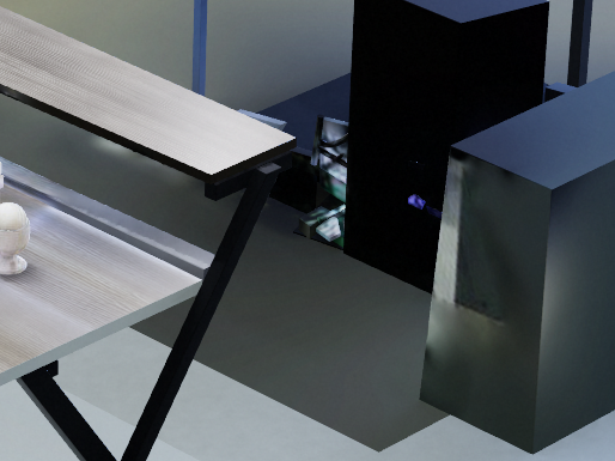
more distant: the surface at [73, 248] or the surface at [303, 163]: the surface at [303, 163]
the egg cup near [11, 261] depth value: 4.43 m
viewer distance to the surface at [80, 299]: 4.38 m
